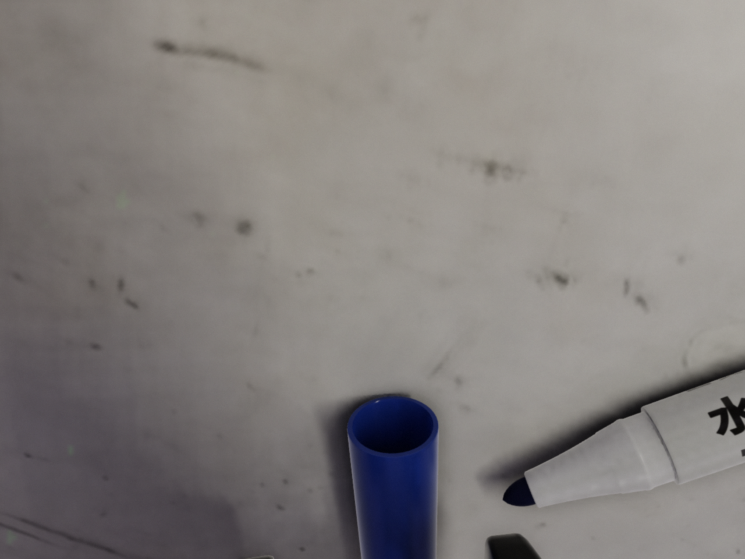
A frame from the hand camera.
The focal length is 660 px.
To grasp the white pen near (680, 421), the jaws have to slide right.
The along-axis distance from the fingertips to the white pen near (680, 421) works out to 1.2 centimeters.
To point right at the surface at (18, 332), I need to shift 5.4 centimeters to the left and 3.1 centimeters up.
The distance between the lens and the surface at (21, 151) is 8.6 centimeters.
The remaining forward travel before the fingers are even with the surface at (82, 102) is 2.1 centimeters.
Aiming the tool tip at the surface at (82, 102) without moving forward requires 3.8 centimeters to the left and 6.5 centimeters up.
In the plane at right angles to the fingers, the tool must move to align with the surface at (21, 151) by 4.7 centimeters to the left and 5.9 centimeters up.
